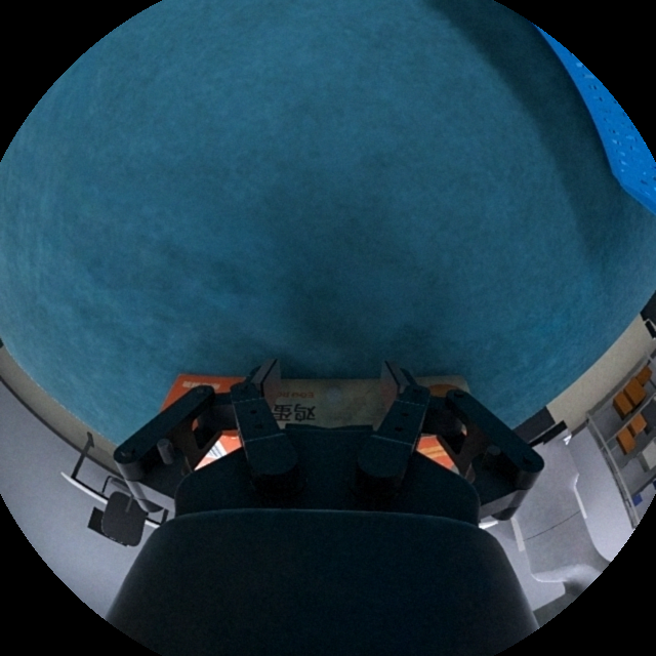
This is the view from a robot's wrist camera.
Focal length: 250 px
The point at <240, 552> has a depth from the camera of 0.7 inches.
For the point at <530, 519> versus the point at <267, 530>, the deeper object is the point at <530, 519>.
The point at <369, 402> and the point at <240, 552> sit about 5.9 inches from each other.
Measured point to point, the point at <267, 530> and the point at <564, 451> are 19.3 inches apart.
The distance from the camera to the point at <299, 593> is 0.5 inches.
